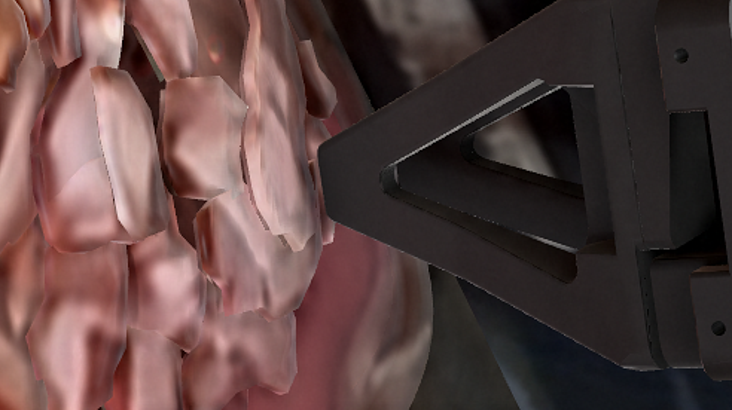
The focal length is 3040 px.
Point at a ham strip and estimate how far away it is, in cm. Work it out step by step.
Pixel: (142, 164)
Edge pixels: (115, 68), (145, 237)
Apparent size = √((145 - 115)² + (237 - 68)²) = 172 px
Real size ≈ 3.0 cm
Distance = focal length · real size / apparent size = 3040 · 3.0 / 172 = 53.0 cm
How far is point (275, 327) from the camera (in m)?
0.571
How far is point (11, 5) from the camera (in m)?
0.494
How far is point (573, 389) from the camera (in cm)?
63.7
